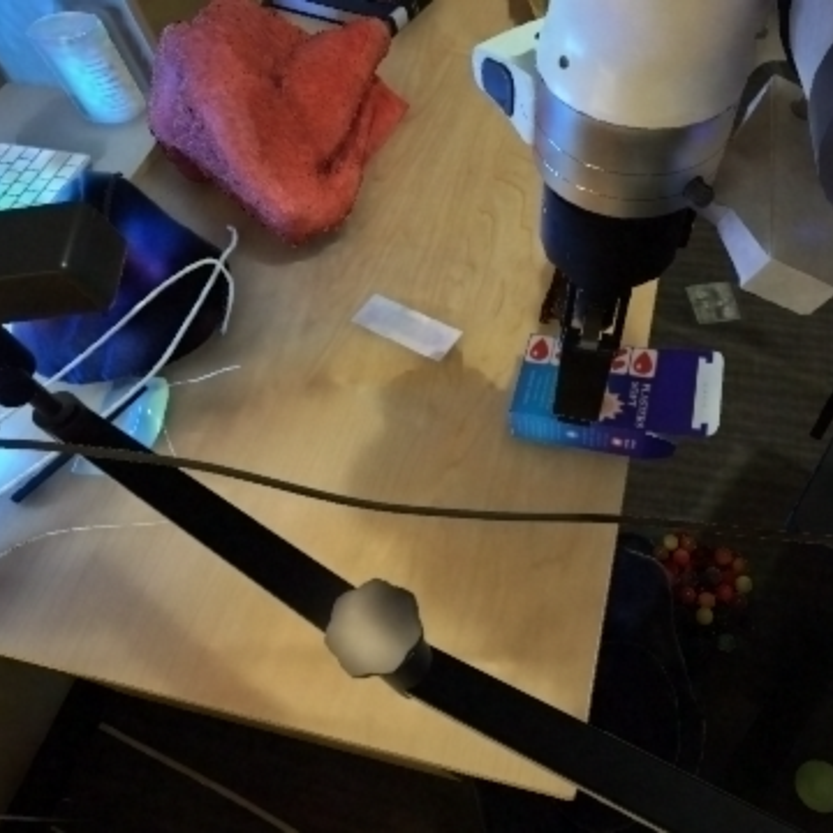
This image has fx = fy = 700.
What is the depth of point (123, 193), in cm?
64.4
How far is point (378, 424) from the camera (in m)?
0.546
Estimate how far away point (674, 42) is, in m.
0.243
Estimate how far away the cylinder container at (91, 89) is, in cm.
77.7
